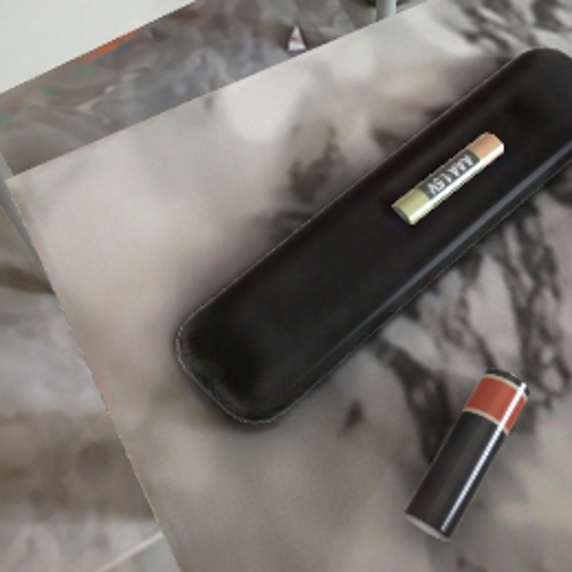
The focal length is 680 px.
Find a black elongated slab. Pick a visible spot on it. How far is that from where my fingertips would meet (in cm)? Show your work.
Where the fingertips would meet: at (294, 480), depth ≈ 8.7 cm
Black elongated slab: at (392, 212), depth ≈ 21.0 cm
Ahead = object depth - fingertip depth = 21.0 - 8.7 = 12.3 cm
Right of the fingertips ≈ 2.9 cm
Down from the fingertips ≈ -5.8 cm
Distance = sqrt(ahead^2 + right^2 + down^2) = sqrt(12.3^2 + 2.9^2 + (-5.8)^2) = 13.9 cm
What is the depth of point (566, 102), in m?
0.224
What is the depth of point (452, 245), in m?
0.208
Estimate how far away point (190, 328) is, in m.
0.197
